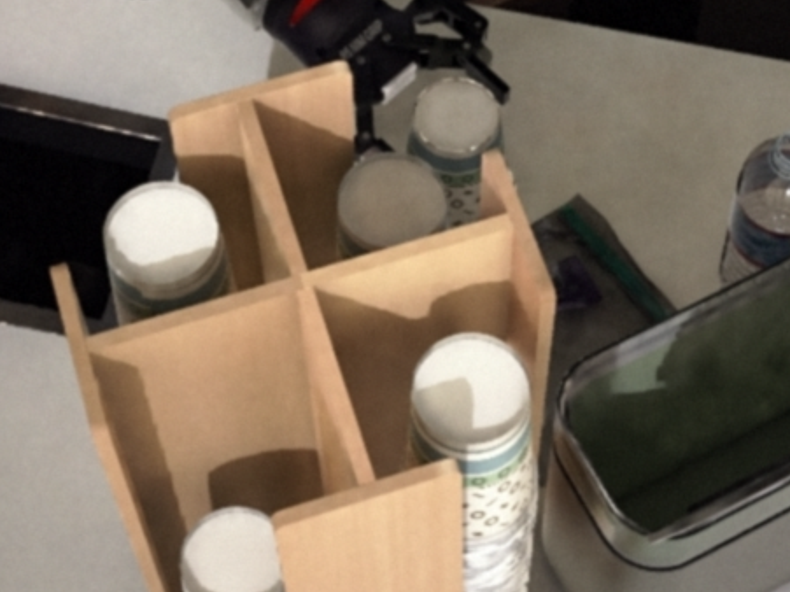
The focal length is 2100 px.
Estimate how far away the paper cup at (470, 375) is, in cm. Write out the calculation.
Physical size ~ 6.0 cm
Edges: (470, 333), (470, 453)
Apparent size = 453 - 333 = 120 px
Distance = focal length * physical size / apparent size = 2100 * 6.0 / 120 = 105.0 cm
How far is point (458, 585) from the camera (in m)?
1.077
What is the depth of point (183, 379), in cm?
103.0
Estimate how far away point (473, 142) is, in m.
1.433
